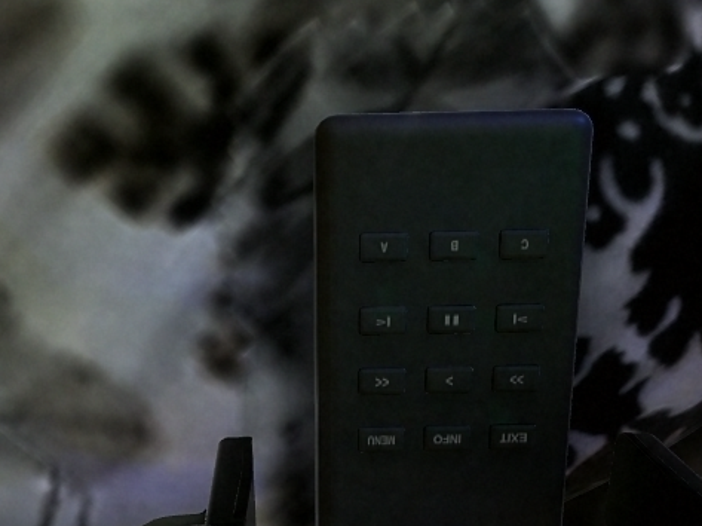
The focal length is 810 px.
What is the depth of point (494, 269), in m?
0.152
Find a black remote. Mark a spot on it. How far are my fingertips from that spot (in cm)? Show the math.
Where the fingertips would meet: at (424, 461), depth: about 16.9 cm
Black remote: at (407, 269), depth: about 15.2 cm
Forward = object depth - fingertip depth = 15.2 - 16.9 = -1.7 cm
Right of the fingertips: about -0.6 cm
Down from the fingertips: about -3.8 cm
Distance = sqrt(forward^2 + right^2 + down^2) = sqrt((-1.7)^2 + (-0.6)^2 + (-3.8)^2) = 4.2 cm
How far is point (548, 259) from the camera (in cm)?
15.1
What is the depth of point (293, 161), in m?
0.158
